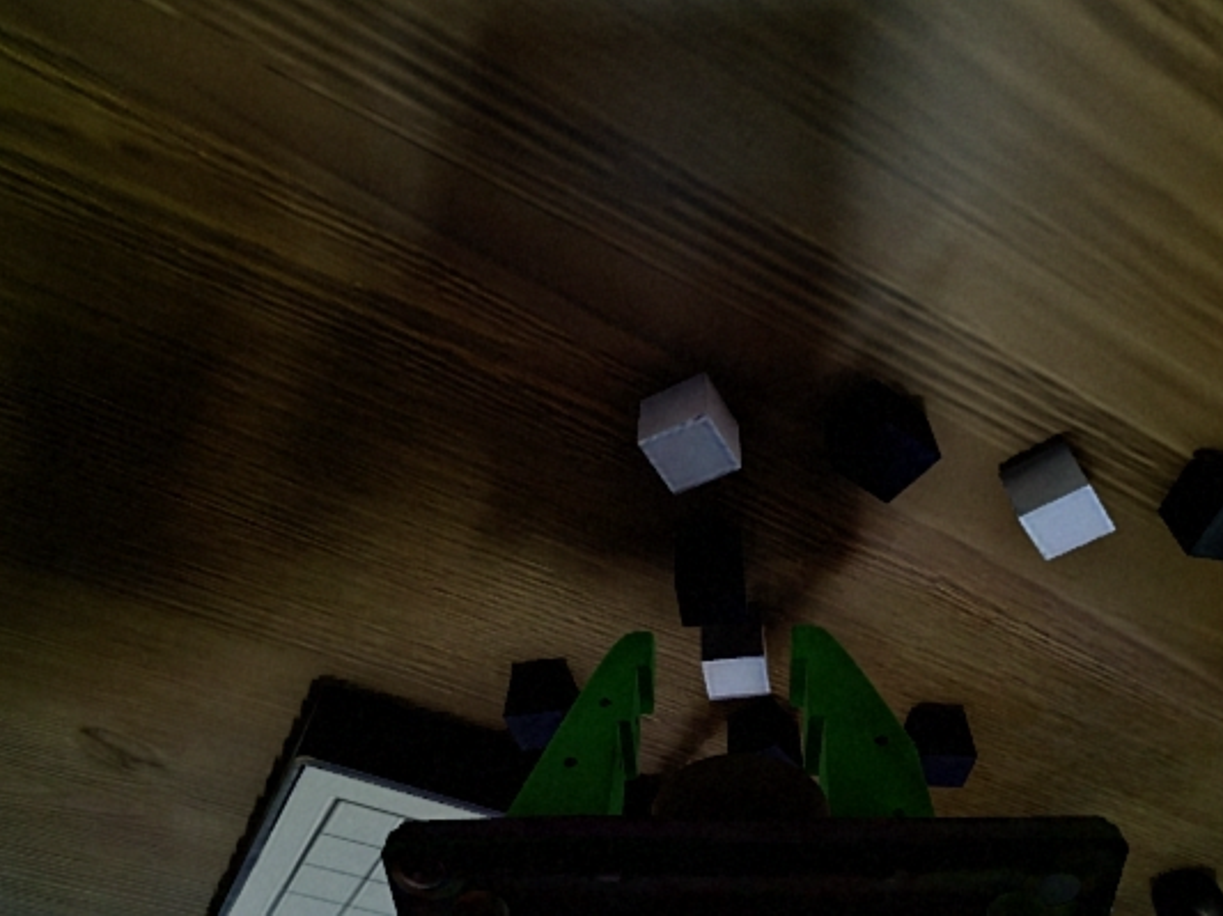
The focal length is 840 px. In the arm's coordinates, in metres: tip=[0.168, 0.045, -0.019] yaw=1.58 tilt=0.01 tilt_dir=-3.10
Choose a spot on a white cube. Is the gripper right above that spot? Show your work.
White cube: pixel (1070, 503)
Going straight down, the gripper lands at: (742, 609)
Gap right in the picture ≈ 0.047 m
Gap up in the picture ≈ 0.022 m
Picture right, in the arm's axes = (cos(yaw), sin(yaw)) = (cos(1.58), sin(1.58)) = (-0.009, 1.000)
Picture up, in the arm's axes = (-sin(yaw), cos(yaw)) = (-1.000, -0.009)
Move = gap right × picture right + gap up × picture up = 0.047 × (-0.009, 1.000) + 0.022 × (-1.000, -0.009) = (-0.022, 0.047) m
New position = tip + move = (0.168, 0.045) + (-0.022, 0.047) = (0.146, 0.092) m
Distance to move = √((-0.022)² + 0.047²) = 0.052 m
Lined up (within 0.02 m)? 0.052 ≥ 0.02, so no
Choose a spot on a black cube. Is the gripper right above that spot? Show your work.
Black cube: pixel (1192, 513)
Going straight down, the gripper lands at: (742, 609)
Gap right in the picture ≈ 0.068 m
Gap up in the picture ≈ 0.016 m
Picture right, in the arm's axes = (cos(yaw), sin(yaw)) = (cos(1.58), sin(1.58)) = (-0.009, 1.000)
Picture up, in the arm's axes = (-sin(yaw), cos(yaw)) = (-1.000, -0.009)
Move = gap right × picture right + gap up × picture up = 0.068 × (-0.009, 1.000) + 0.016 × (-1.000, -0.009) = (-0.017, 0.068) m
New position = tip + move = (0.168, 0.045) + (-0.017, 0.068) = (0.151, 0.113) m
Distance to move = √((-0.017)² + 0.068²) = 0.070 m
Lined up (within 0.02 m)? 0.070 ≥ 0.02, so no
